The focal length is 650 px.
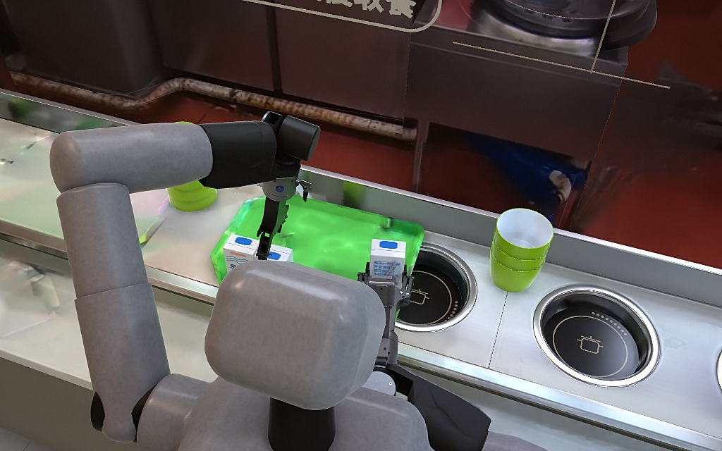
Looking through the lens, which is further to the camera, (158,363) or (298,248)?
(298,248)

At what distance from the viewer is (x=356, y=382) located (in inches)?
23.62

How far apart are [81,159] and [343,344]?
41.0cm

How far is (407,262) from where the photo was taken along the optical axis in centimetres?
135.3

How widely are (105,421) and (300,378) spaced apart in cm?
32.5

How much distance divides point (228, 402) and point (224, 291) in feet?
0.622

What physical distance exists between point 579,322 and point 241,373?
91.9 centimetres

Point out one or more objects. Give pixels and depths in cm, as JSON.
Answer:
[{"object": "black burner", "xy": [577, 344], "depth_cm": 127.8}]

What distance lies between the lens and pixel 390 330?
1078 mm

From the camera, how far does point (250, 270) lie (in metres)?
0.594

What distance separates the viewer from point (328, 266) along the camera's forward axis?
1.348 metres

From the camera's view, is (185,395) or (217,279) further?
(217,279)

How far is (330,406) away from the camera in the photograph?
58.3 centimetres

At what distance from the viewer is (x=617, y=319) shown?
132.0cm

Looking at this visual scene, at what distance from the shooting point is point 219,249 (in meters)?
1.361

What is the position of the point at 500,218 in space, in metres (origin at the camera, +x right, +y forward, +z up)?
(0.270, 1.263, 0.014)

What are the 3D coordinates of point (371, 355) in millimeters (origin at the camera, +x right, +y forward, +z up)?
(10, 635, -127)

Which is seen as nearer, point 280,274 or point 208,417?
point 280,274
